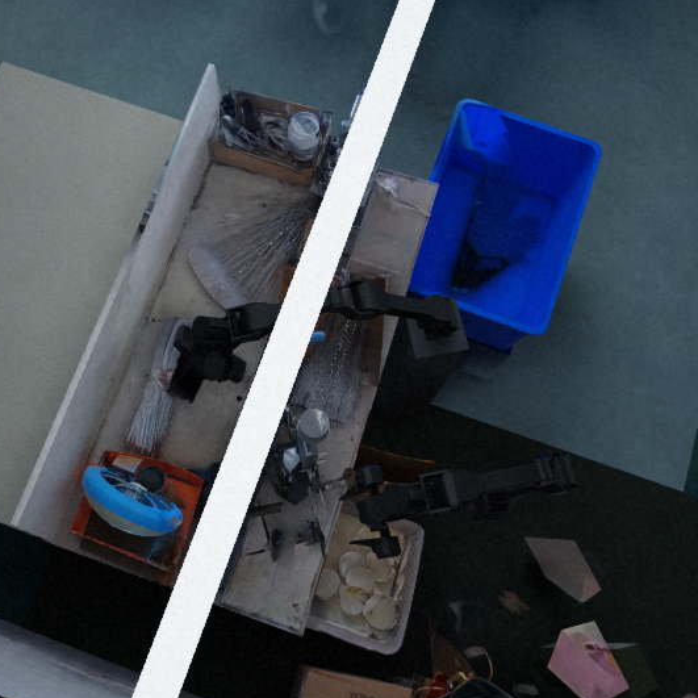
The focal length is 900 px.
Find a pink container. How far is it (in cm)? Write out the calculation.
Location: (575, 646)
Endpoints: (560, 678), (610, 652)
Apparent size = √((610 − 560)² + (678 − 652)²) = 56 px
Real size ≈ 13.4 cm
Distance from the camera = focal length × real size ÷ apparent size = 900 × 13.4 ÷ 56 = 215.4 cm
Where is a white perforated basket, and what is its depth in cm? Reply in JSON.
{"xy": [402, 581], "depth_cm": 234.1}
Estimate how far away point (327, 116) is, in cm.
236.9
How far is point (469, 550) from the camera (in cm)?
279.2
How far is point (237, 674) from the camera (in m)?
2.666
